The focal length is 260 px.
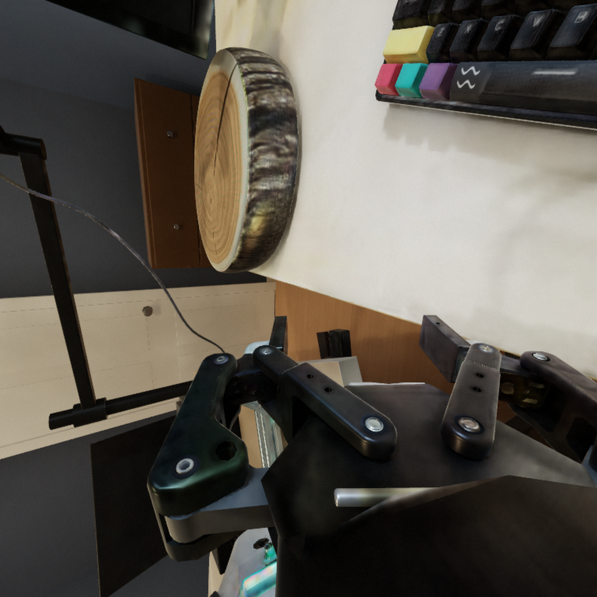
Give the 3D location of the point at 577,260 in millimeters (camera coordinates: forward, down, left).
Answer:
(146, -22, -157)

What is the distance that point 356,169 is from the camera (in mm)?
282

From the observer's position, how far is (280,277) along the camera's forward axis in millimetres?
458

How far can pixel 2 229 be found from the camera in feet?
4.24

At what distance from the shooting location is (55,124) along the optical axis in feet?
4.31

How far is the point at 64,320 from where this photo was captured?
429mm

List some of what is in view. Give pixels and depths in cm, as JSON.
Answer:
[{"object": "round log print disc", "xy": [267, 147], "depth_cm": 33.9}]

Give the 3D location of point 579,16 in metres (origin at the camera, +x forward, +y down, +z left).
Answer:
(0.118, -0.128, -0.127)

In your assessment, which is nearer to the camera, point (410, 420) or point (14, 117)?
point (410, 420)

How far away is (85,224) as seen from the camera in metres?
1.45

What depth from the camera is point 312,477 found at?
0.210ft

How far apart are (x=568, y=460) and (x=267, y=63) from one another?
47.7 centimetres

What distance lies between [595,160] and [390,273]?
0.14m

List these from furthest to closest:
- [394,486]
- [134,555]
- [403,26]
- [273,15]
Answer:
[134,555]
[273,15]
[403,26]
[394,486]

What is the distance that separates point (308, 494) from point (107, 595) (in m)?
0.94

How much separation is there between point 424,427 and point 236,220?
1.204 feet

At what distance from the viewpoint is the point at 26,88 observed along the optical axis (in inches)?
48.85
